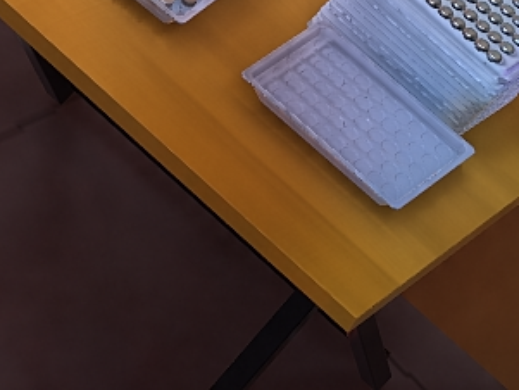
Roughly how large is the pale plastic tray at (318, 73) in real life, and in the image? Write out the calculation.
Actual size ≈ 14.3 cm
Opposite edges: (279, 48), (433, 182)
Apparent size = sqrt((433 - 279)^2 + (182 - 48)^2) = 204 px
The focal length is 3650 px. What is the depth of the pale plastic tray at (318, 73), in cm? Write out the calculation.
Depth = focal length * actual size / apparent size = 3650 * 14.3 / 204 = 255.9 cm
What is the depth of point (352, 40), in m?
2.58
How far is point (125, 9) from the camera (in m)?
2.55
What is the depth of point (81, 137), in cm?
322.9
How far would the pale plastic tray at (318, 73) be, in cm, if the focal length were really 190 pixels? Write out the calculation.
Depth = focal length * actual size / apparent size = 190 * 14.3 / 204 = 13.3 cm
